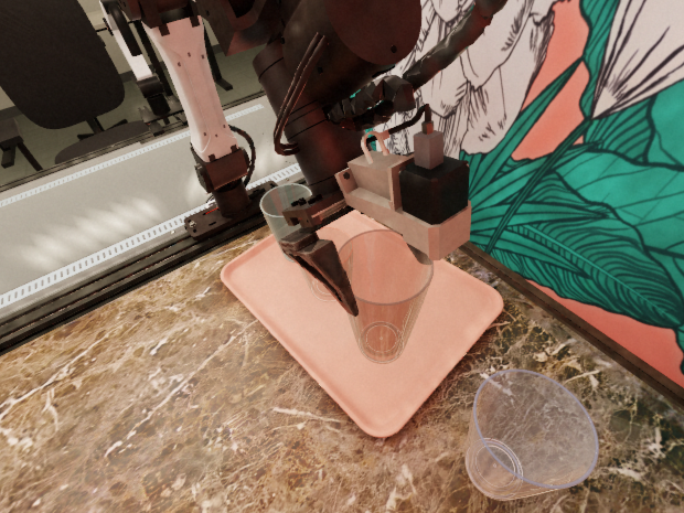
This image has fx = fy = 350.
At what distance from the camera does point (218,4) appear?
a) 211 mm
b) 783 mm
c) 406 mm
d) 1510 mm
=> a) 211 mm
Estimate how far from the lens point (148,497) is.
a) 375 mm
b) 217 mm
c) 125 mm
=> a) 375 mm
When you look at this photo, can you tell me which of the two, point (572,253) or point (21,314), is positioned farther away from the camera that took it?
a) point (21,314)
b) point (572,253)
=> a) point (21,314)
Let me know whether point (516,97) is farther from the camera than 200 mm.
a) No
b) Yes
=> b) Yes
Tell me the distance from the camera to point (217,215).
a) 671 mm
b) 142 mm
c) 308 mm
d) 65 mm
=> a) 671 mm
depth from camera for point (248,426)
a) 1345 mm
b) 748 mm
c) 416 mm
=> c) 416 mm
